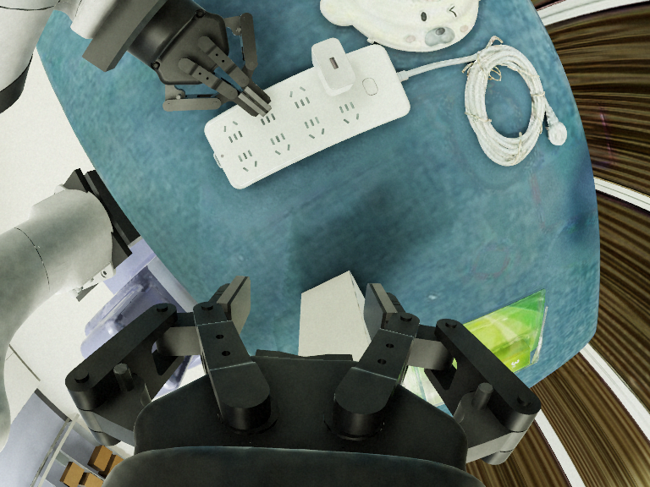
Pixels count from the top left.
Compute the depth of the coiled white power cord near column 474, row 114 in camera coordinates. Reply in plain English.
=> About 0.302 meters from the camera.
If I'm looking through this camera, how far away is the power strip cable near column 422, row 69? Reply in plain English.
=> Approximately 0.284 meters.
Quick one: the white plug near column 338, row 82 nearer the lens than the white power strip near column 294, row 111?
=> Yes.
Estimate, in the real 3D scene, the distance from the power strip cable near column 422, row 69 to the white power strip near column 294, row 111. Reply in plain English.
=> That's roughly 0.165 meters.
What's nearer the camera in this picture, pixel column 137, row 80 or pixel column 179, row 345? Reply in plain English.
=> The nearer one is pixel column 179, row 345.
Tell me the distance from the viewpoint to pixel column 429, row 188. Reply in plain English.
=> Around 0.356 meters.
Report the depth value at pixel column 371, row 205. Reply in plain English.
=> It's 0.364 meters away.
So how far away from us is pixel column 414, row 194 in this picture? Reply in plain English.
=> 0.359 meters, roughly.
